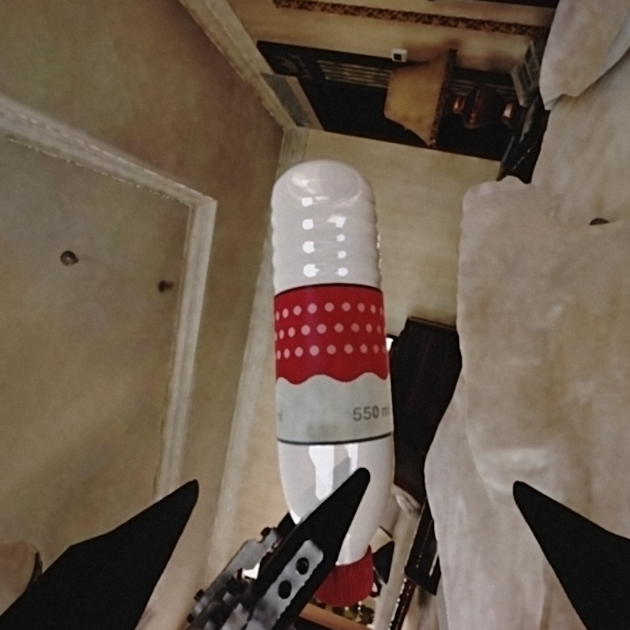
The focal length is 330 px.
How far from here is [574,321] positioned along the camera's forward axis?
37.5cm

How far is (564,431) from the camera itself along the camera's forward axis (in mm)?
322

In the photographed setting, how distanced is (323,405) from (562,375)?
0.356 m

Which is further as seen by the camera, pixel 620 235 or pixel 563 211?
pixel 563 211

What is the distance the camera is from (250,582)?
125 millimetres

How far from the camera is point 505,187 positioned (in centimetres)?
118.8

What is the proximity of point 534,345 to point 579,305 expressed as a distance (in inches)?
2.95

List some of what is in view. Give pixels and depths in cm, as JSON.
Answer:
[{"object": "white bottle", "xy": [333, 354], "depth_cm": 15.6}]

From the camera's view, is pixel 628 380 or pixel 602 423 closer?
pixel 628 380

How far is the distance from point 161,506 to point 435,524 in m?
1.357

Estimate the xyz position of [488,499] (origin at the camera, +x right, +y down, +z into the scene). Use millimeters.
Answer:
(422, 449, 728)

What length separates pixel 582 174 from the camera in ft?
2.914

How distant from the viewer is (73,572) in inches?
2.62

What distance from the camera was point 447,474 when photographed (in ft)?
3.705

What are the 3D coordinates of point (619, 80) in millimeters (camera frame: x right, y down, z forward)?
(767, -578, 800)

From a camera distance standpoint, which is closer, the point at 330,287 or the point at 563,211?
the point at 330,287

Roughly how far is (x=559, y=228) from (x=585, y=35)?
589 millimetres

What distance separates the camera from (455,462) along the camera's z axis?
105.2cm
